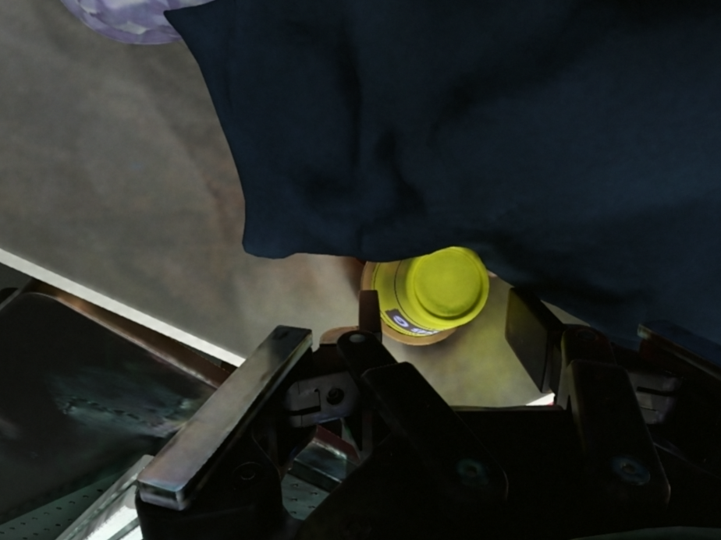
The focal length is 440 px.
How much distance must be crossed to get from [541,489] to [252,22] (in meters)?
0.118

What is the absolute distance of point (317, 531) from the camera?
7.1 cm

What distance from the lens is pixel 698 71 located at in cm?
8.2

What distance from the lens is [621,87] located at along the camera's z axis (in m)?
0.087

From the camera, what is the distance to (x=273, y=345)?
11.5cm

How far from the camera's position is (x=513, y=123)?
0.304 feet

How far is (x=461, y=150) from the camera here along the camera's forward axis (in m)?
0.101

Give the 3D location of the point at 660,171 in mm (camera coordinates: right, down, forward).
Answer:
(67, -22, 99)

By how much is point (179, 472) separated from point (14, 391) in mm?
334

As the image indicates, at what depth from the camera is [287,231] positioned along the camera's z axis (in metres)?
0.153

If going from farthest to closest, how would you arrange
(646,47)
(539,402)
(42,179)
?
(539,402)
(42,179)
(646,47)

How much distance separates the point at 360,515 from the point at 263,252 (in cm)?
10.4

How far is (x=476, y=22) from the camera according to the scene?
89 mm

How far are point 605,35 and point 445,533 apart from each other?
0.309 ft

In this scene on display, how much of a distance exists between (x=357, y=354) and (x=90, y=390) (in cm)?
28.6

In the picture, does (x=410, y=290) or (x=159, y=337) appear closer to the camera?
(x=410, y=290)

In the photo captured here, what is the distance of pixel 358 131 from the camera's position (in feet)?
0.386

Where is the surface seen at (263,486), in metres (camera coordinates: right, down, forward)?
(-0.017, 0.037, 0.076)

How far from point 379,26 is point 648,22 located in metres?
0.052

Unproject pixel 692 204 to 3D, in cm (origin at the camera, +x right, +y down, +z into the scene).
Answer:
(7.9, -1.6, 10.6)

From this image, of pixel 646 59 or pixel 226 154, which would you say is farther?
pixel 226 154

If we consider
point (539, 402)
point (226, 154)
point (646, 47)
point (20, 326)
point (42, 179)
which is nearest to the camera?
point (646, 47)

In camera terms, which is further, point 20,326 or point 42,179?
point 20,326
